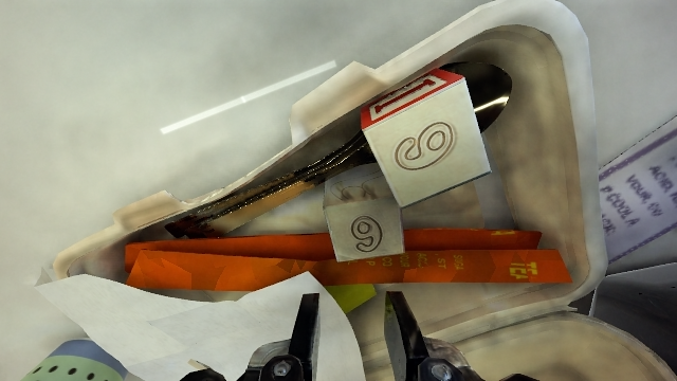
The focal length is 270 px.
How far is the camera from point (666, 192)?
0.444ft

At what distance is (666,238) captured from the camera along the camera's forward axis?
15.4cm

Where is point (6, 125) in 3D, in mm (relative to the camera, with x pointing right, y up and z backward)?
(-149, 29, -121)

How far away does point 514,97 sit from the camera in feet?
0.34

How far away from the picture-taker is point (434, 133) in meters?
0.08

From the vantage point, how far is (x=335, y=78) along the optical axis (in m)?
0.08

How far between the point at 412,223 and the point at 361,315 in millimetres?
72

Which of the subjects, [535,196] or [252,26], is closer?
[252,26]

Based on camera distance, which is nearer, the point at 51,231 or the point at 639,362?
the point at 639,362

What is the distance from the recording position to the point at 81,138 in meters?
0.12

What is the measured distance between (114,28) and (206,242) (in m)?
0.10

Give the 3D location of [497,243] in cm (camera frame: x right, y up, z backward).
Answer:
(8.3, -2.8, -13.9)

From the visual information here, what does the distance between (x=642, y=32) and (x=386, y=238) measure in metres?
0.12

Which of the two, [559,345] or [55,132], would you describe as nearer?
[55,132]

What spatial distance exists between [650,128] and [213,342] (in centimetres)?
24.7

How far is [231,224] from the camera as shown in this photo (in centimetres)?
13.6

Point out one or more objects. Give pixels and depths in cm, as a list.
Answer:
- utensil [359,156]: 11.1 cm

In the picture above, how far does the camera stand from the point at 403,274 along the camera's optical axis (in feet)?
0.45
